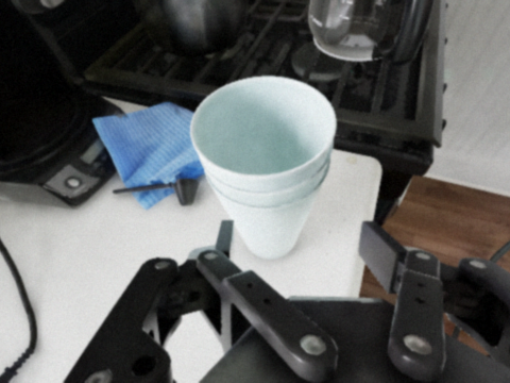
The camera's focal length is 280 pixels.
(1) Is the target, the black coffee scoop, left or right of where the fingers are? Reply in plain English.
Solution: Going by the photo, left.
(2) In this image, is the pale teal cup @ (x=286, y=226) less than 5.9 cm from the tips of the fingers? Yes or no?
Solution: Yes.
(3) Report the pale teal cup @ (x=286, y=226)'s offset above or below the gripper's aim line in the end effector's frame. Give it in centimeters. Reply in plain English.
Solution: In the end effector's frame, the vertical correction needed to align with the pale teal cup @ (x=286, y=226) is 1.3 cm down.
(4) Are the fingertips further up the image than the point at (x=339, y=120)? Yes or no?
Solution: No.
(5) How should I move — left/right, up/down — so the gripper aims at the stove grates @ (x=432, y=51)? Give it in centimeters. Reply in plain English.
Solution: 24.4 cm right and 14.5 cm up in the end effector's frame.
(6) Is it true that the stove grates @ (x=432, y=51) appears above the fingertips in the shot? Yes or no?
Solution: Yes.
